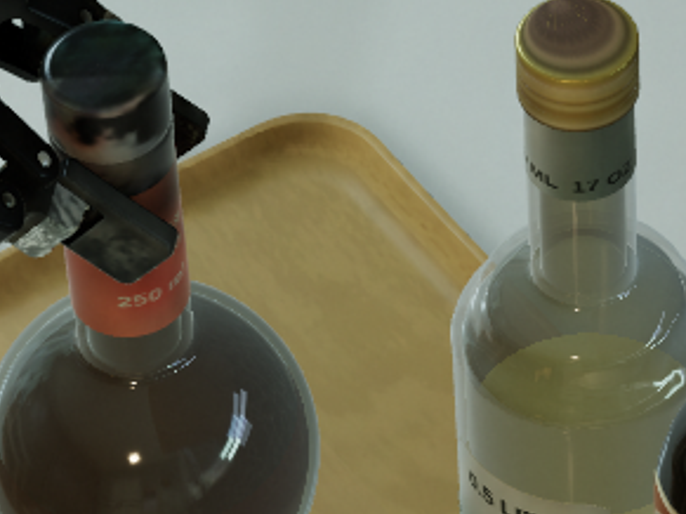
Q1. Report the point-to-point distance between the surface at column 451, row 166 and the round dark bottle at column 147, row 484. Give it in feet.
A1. approx. 0.9 feet

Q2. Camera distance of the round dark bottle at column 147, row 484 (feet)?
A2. approx. 5.9 feet

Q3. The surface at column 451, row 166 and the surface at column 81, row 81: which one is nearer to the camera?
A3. the surface at column 81, row 81

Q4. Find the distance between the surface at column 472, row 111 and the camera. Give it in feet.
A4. approx. 6.7 feet

